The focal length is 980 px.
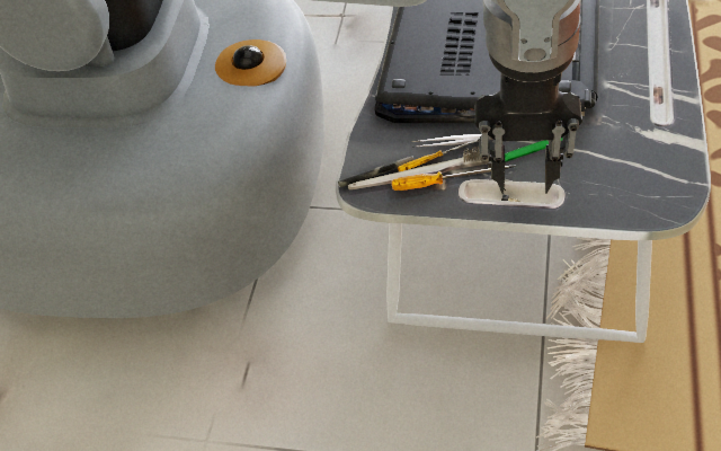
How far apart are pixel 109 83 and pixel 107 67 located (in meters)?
0.020

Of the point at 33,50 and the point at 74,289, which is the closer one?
the point at 33,50

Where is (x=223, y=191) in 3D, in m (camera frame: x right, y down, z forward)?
(-0.164, -0.041, 1.171)

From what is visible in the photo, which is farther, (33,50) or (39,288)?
(39,288)

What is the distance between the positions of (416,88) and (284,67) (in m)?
0.209

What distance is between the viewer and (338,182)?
42.83 inches

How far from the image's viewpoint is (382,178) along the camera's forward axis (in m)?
1.088

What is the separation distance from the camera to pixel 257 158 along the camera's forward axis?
1.198 m

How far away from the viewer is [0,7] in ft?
3.573

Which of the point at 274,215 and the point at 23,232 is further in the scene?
the point at 274,215

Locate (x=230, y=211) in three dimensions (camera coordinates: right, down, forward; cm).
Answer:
(-15.8, -1.7, 118.2)

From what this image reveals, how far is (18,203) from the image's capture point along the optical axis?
1.164 m

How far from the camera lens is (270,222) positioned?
1249mm

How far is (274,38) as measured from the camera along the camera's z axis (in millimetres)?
1318

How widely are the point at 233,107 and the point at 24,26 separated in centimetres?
26.4

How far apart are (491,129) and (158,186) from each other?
1.510ft

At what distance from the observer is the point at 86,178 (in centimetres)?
116.7
